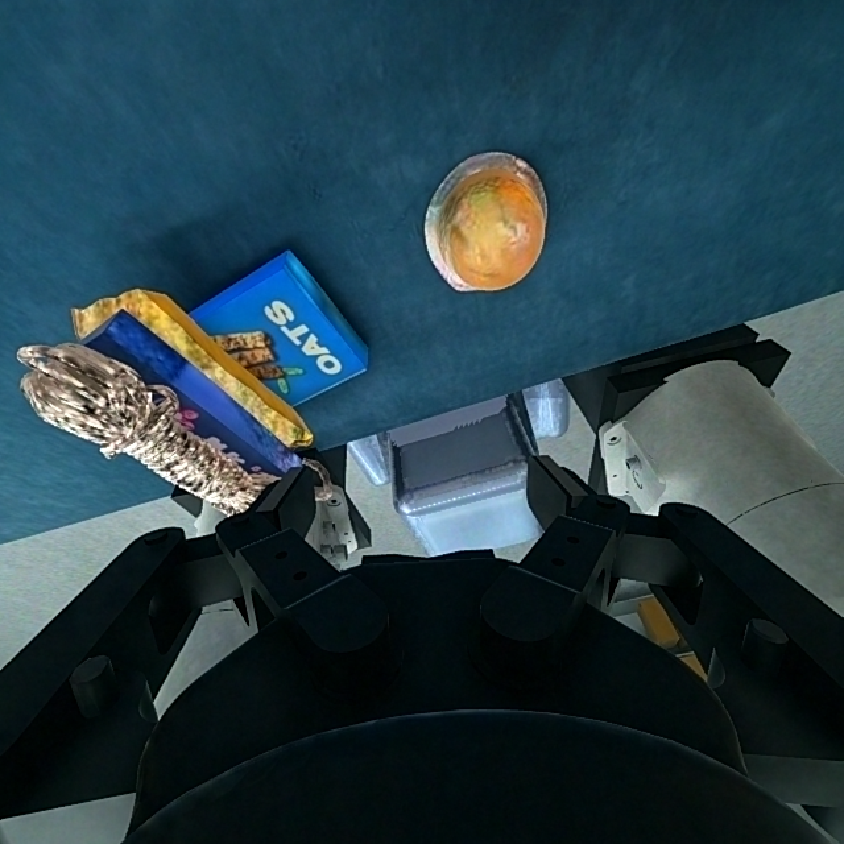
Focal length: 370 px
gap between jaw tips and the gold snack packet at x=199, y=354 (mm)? Roughly 195 millimeters
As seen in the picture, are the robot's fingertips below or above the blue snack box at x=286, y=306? Below
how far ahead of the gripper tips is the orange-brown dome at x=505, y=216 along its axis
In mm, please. Roughly 112 millimeters
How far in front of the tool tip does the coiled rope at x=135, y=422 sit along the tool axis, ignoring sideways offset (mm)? Roughly 59 millimeters
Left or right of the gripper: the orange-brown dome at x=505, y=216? Right
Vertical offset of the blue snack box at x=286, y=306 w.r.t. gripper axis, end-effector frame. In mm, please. Up by 71 millimeters
